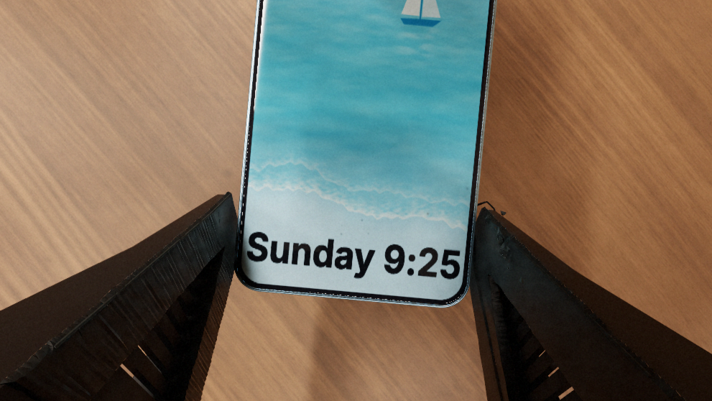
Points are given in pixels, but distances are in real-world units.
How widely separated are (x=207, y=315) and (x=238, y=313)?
9.7cm

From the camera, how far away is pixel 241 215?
0.328ft

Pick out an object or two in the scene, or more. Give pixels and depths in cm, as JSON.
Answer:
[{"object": "phone", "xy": [371, 150], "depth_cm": 9.9}]

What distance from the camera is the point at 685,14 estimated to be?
0.18m

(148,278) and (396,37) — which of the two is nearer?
(148,278)

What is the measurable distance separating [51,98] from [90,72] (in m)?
0.02

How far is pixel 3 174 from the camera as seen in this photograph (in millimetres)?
174

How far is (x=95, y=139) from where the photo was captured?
0.17 m

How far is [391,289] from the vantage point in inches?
3.92

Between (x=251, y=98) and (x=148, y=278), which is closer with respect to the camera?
(x=148, y=278)

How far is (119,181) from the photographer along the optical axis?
0.574ft

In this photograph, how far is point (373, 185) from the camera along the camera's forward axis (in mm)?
99

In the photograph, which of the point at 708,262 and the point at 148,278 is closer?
the point at 148,278

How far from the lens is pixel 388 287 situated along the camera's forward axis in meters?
0.10

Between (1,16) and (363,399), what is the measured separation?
0.891ft

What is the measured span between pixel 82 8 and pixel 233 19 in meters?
0.08

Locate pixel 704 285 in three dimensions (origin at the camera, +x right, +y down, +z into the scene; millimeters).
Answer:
(186, 45, 177)

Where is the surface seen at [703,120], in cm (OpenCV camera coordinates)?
(18.5, -4.3, 17.7)
